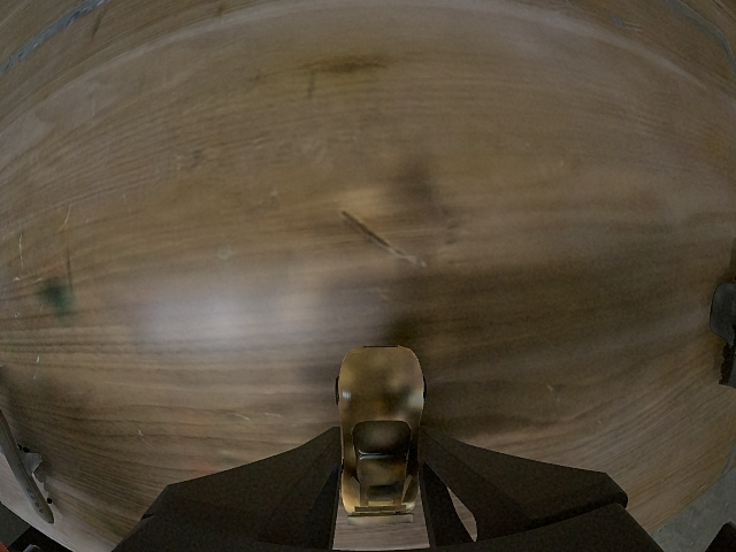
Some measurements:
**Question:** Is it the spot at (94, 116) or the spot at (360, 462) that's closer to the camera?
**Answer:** spot at (360, 462)

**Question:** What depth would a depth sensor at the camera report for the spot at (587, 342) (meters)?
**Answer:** 0.128

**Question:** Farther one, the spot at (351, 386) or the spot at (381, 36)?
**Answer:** spot at (381, 36)

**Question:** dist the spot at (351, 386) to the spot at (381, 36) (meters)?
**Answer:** 0.142

